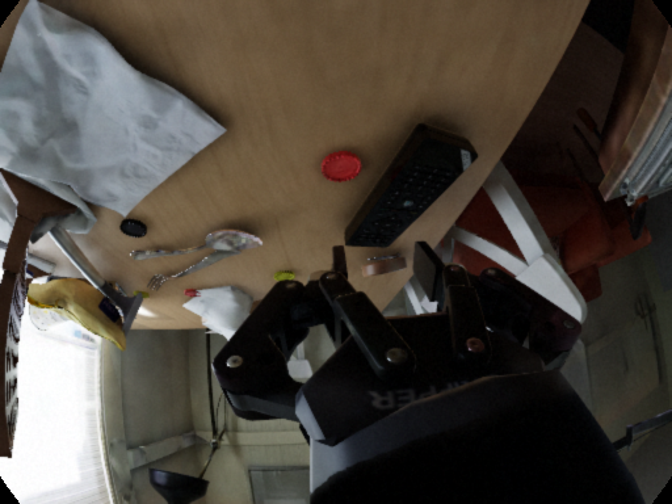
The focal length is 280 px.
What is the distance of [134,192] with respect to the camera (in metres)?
0.198

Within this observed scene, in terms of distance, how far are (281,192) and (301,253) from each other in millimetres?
135

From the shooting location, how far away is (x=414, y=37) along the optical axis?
0.121m

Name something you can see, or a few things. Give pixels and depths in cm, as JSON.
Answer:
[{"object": "yellow pouch", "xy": [91, 314], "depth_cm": 31.5}, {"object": "white paper", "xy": [61, 118], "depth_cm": 10.2}, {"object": "red disc", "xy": [336, 171], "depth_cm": 21.9}, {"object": "spatula", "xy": [95, 277], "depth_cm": 27.5}]

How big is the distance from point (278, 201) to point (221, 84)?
131 millimetres

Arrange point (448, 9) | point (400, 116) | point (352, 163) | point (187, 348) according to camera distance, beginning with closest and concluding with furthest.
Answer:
1. point (448, 9)
2. point (400, 116)
3. point (352, 163)
4. point (187, 348)

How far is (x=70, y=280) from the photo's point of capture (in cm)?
30.1

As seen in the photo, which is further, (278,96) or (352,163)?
(352,163)

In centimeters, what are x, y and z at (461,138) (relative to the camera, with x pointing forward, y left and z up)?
(18.2, -9.4, 8.5)

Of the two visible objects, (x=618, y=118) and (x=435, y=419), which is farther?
(x=618, y=118)

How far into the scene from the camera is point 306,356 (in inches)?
54.42

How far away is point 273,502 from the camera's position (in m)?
1.007

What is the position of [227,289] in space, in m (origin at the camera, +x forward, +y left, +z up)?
(0.440, 0.181, -0.063)

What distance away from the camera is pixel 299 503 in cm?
101.4

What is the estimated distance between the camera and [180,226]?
0.265 meters

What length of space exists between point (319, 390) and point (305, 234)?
0.256m

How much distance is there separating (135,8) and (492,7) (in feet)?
0.632

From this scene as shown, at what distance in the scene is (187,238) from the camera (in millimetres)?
288
